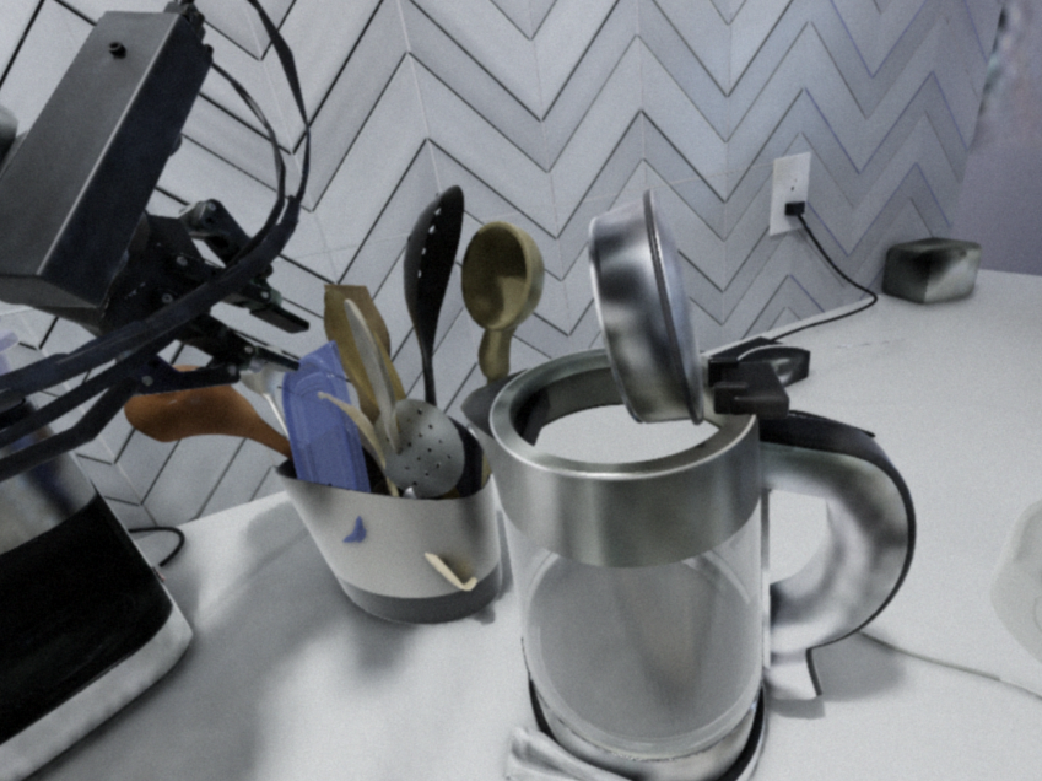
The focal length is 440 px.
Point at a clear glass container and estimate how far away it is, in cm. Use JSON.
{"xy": [678, 679], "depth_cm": 20.8}
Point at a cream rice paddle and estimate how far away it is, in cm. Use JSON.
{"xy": [368, 434], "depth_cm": 33.2}
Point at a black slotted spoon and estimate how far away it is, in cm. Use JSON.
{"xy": [447, 222], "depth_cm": 31.5}
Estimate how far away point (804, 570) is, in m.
0.255
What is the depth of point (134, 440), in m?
0.523
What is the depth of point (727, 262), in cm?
75.4
